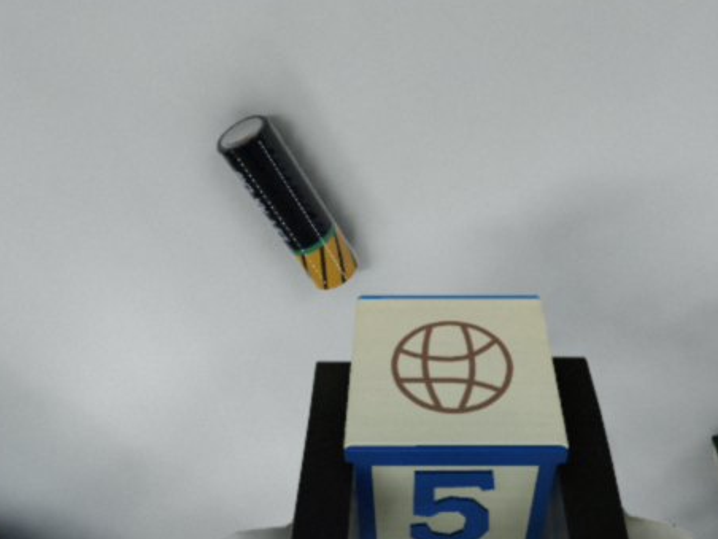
How distant is the aa battery @ (258, 153) from the wooden block @ (426, 480)? 9.9 cm
In this picture, how far from the camera is the aa battery @ (258, 153)? 17.5 cm
Who is nearer to the camera, the wooden block @ (426, 480) or point (348, 162)? the wooden block @ (426, 480)
Give the depth of point (121, 201) relative to the camera. 20.4 cm
